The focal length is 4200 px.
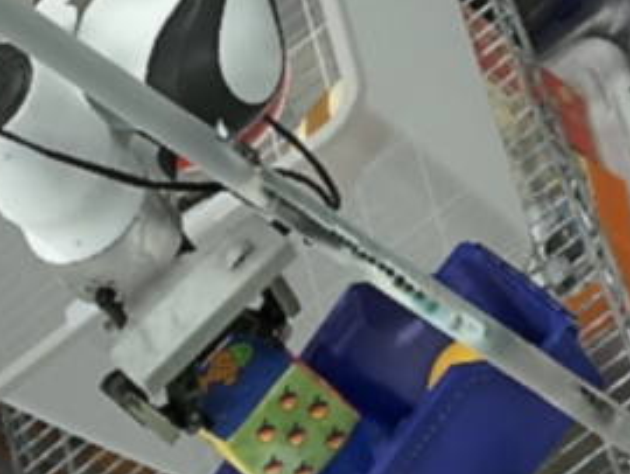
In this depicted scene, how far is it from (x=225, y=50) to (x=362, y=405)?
42.8cm

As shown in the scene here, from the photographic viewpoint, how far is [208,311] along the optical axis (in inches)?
105.43

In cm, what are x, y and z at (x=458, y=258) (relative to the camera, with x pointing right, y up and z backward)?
(10.1, -1.5, -296.0)

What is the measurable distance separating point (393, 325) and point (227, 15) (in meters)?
0.399

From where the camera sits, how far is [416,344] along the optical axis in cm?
296.9

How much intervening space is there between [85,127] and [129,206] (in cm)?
6.7

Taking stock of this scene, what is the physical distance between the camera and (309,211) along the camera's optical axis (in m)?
2.624

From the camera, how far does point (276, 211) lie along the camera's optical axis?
8.573 ft

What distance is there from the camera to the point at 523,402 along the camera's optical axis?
2881mm

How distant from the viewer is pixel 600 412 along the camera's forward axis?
2.810 meters

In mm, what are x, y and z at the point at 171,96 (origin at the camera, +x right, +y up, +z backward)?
(-90, 88, -2629)

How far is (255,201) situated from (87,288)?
16.1cm

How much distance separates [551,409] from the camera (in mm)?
2899

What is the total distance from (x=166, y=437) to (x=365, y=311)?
209 mm

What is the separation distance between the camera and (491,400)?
286.4 centimetres

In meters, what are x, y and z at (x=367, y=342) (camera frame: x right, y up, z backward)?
(0.037, -0.074, -2.952)

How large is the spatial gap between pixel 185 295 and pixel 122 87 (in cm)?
21.5

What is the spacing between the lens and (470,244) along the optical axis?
2958 mm
